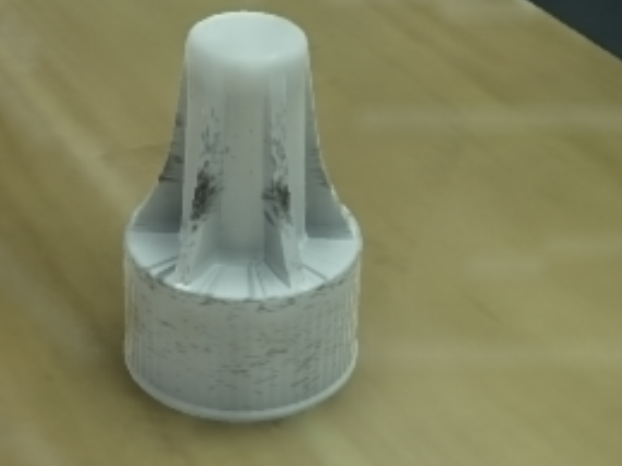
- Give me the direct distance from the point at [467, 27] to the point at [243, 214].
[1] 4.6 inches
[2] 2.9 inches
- 1
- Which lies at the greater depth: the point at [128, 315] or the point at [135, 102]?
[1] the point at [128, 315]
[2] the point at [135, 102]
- 2
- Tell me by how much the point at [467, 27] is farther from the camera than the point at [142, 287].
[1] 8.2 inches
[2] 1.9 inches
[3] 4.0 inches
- 3
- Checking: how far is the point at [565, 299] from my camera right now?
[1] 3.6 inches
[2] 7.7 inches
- 2
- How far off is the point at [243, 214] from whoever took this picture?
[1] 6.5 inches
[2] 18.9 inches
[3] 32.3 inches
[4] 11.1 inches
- 1
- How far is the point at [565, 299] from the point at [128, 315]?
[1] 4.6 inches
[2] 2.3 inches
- 2
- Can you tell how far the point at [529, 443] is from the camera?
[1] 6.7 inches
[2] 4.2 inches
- 1
